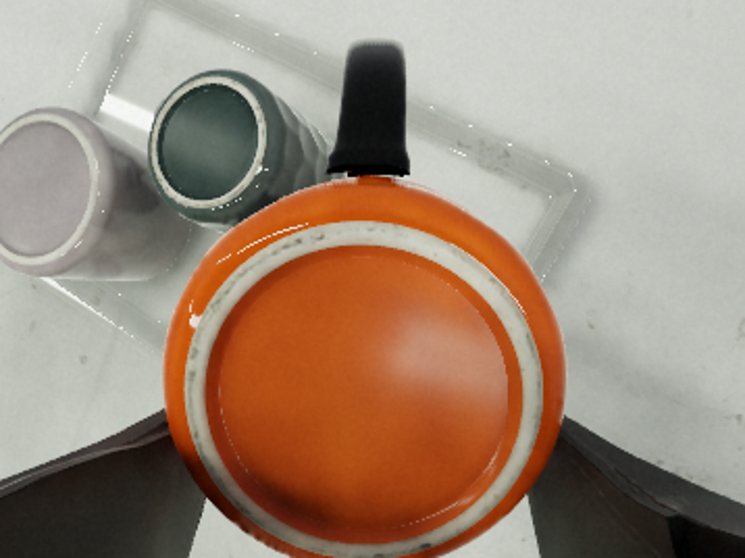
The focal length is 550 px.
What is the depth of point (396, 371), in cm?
10.8
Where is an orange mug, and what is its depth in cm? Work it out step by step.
Pixel: (354, 350)
Edge pixels: (170, 431), (505, 237)
Size in the image = sqrt((505 - 170)^2 + (431 - 237)^2) = 387 px
Real size ≈ 7.5 cm
Distance from the camera = focal length * real size / size in the image = 550 * 7.5 / 387 = 10.7 cm
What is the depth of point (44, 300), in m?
0.438
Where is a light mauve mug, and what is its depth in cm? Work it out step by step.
Pixel: (84, 182)
Edge pixels: (80, 278), (87, 116)
Size in the image = sqrt((87 - 80)^2 + (278 - 116)^2) = 162 px
Real size ≈ 9.7 cm
Distance from the camera = focal length * real size / size in the image = 550 * 9.7 / 162 = 32.9 cm
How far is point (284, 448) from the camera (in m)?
0.111
